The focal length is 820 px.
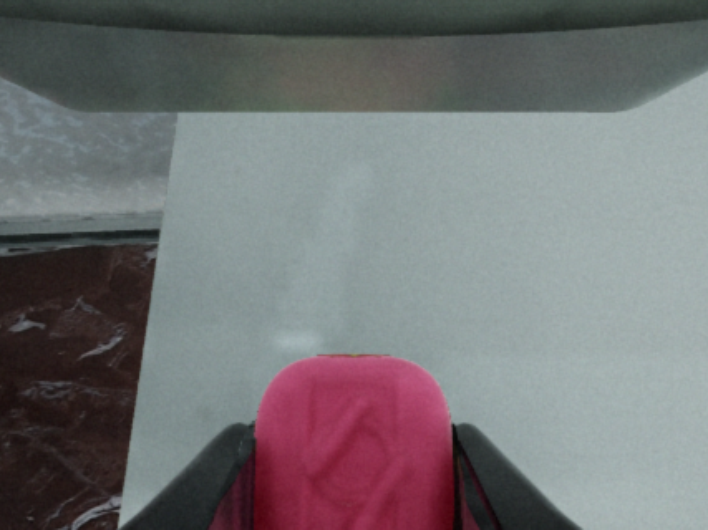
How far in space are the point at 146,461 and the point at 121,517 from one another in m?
0.012

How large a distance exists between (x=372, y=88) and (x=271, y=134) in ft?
0.659

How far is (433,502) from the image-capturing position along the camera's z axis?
9.6cm

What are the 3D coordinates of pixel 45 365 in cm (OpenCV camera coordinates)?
(-21.1, 6.9, 56.6)

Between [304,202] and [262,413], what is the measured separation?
0.367 ft

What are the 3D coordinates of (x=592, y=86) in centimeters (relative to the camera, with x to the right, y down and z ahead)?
(0.7, -0.5, 2.3)

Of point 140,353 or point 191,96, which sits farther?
point 140,353

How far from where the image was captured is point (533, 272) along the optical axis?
0.654ft

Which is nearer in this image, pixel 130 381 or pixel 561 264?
pixel 561 264

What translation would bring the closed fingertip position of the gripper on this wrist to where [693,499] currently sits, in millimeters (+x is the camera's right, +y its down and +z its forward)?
(72, 21, 57)

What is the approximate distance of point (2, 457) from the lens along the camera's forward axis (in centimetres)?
53.5

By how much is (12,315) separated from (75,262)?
0.186 ft

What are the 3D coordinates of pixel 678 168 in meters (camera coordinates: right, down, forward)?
(0.085, -0.025, 0.214)

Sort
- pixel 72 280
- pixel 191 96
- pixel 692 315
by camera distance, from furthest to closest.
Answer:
1. pixel 72 280
2. pixel 692 315
3. pixel 191 96

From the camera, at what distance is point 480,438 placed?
0.344ft

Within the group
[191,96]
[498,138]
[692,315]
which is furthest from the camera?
[498,138]

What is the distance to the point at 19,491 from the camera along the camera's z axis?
524mm

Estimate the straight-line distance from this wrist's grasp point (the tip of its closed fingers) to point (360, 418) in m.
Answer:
0.019

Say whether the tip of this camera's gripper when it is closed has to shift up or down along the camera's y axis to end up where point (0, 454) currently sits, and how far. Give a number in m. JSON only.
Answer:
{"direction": "down", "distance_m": 0.094}

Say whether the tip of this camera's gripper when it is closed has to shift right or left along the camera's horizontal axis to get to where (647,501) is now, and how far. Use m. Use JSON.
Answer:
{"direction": "right", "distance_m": 0.062}

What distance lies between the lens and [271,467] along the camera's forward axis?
9.8cm

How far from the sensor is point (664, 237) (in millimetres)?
204

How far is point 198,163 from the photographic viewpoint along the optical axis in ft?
0.708

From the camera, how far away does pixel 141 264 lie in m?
0.603

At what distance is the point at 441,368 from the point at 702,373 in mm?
59

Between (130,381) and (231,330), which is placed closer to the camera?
(231,330)

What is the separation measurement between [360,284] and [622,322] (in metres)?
0.062
